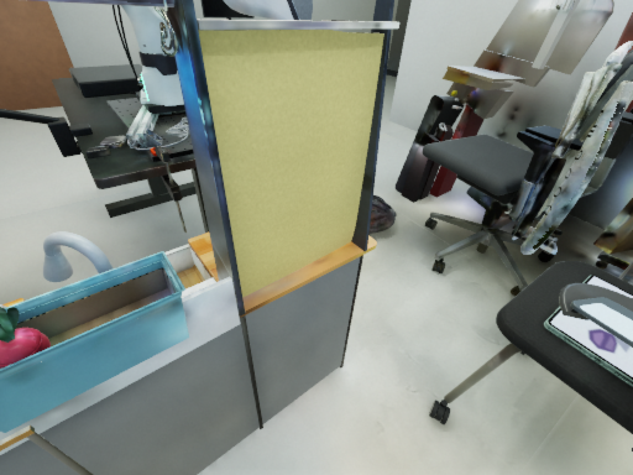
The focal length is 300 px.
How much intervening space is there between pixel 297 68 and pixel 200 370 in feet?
1.89

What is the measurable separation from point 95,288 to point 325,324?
1.866 ft

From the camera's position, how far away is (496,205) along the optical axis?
138.3 centimetres

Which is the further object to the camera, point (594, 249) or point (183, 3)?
point (594, 249)

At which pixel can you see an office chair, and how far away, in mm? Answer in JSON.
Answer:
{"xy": [584, 149], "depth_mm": 943}

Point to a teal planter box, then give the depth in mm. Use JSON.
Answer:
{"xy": [125, 322], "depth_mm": 394}

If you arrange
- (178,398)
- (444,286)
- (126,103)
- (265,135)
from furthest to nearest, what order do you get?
(444,286) → (126,103) → (178,398) → (265,135)

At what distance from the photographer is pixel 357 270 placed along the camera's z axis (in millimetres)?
808

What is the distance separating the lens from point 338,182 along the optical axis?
61.9 cm

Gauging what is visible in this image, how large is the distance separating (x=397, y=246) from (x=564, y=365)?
1.08 m

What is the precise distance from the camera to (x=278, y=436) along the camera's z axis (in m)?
0.94

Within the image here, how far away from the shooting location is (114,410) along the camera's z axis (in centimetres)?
51.7

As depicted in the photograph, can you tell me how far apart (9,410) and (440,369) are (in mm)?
1171

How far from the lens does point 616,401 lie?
0.59m

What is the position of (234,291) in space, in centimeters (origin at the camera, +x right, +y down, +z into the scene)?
(-14.9, 9.8, 55.1)

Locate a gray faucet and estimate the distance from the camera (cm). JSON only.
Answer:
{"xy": [52, 267], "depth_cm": 46.0}

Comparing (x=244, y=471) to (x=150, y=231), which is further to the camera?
(x=150, y=231)

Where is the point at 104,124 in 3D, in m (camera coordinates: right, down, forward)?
(-0.695, -0.371, 0.993)

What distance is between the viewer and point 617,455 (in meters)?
0.94

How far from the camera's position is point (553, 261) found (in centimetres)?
165.8
